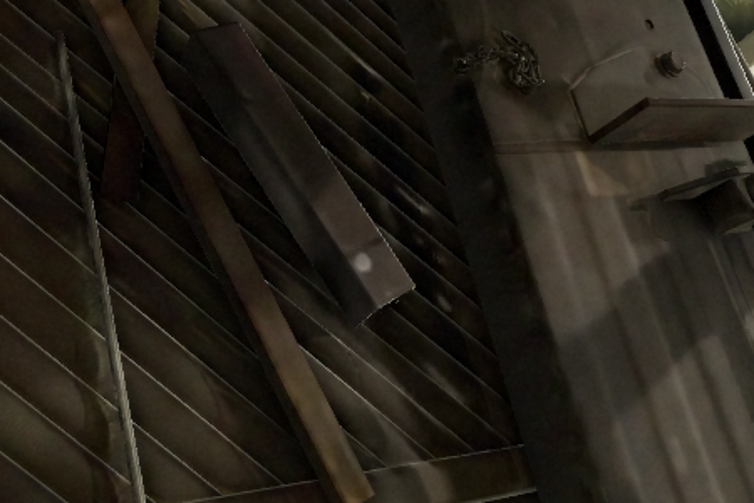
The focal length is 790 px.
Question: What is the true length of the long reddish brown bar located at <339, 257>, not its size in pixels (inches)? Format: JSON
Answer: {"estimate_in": 6.8}

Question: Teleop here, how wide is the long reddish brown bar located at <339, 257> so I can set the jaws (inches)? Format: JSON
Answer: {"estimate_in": 1.5}

